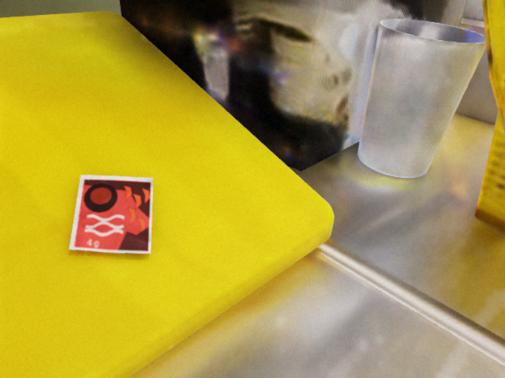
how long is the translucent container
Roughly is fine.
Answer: 17 centimeters.
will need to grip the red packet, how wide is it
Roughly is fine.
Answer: 5 centimeters.
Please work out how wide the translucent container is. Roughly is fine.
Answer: 9 centimeters.
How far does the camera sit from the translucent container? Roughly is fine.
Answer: 38 centimeters.
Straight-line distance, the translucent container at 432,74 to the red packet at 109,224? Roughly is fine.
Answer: 31 centimeters.
